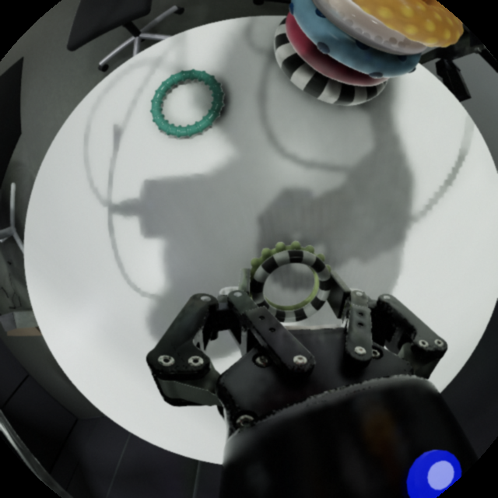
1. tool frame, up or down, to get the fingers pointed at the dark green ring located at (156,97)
Move up.
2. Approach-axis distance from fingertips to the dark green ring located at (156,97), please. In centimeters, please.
1.0cm forward.
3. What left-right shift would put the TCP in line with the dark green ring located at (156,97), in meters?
Maybe 0.107m left.
